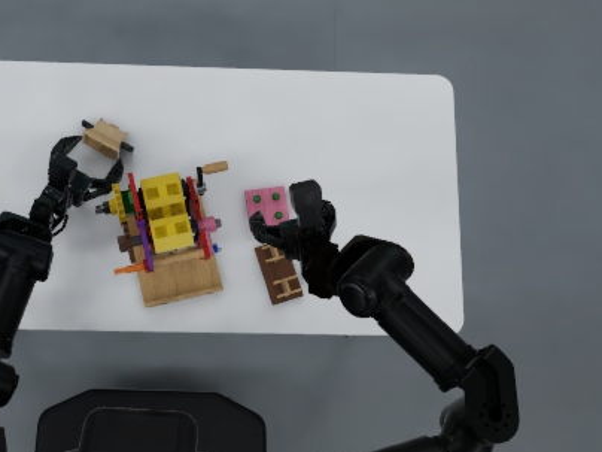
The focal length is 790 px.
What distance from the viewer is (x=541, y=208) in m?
2.705

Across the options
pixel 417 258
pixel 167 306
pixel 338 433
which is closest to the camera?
pixel 167 306

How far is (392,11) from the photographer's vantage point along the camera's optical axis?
277.6 centimetres

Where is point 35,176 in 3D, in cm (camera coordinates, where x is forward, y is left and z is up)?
(167.7, 57.8, 10.7)

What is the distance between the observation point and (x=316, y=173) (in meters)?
1.780

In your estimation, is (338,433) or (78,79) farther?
(338,433)

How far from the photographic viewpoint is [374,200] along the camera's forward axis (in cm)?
178.9

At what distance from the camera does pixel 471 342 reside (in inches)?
101.26

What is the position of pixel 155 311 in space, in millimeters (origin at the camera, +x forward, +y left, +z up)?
(1663, 309, -181)

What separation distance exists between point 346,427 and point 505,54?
1.368 meters

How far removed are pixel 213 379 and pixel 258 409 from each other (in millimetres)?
164

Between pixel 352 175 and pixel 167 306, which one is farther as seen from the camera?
pixel 352 175

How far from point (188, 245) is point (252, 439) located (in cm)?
79.6

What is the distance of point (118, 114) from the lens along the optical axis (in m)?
1.735

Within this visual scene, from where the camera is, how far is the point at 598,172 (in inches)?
108.77

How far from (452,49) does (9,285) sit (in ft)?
6.107

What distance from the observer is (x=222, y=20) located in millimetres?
2674
